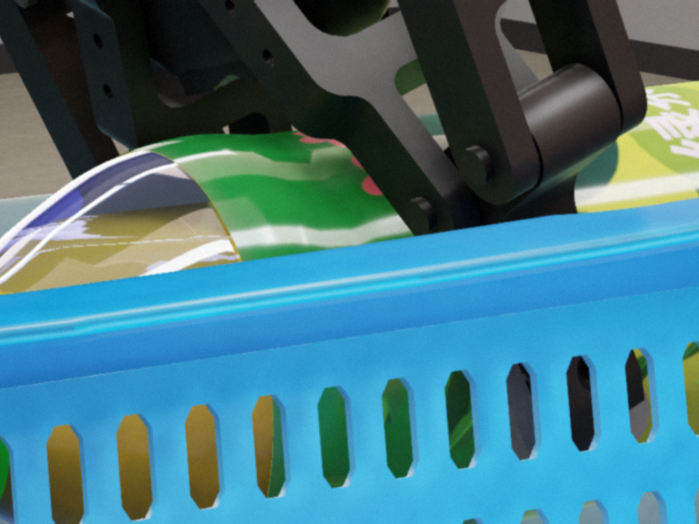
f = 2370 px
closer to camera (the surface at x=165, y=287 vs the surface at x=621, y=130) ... the surface at x=165, y=287
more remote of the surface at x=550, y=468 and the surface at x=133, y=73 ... the surface at x=133, y=73
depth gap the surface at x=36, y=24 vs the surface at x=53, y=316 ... 15 cm
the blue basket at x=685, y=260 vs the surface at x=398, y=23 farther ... the surface at x=398, y=23
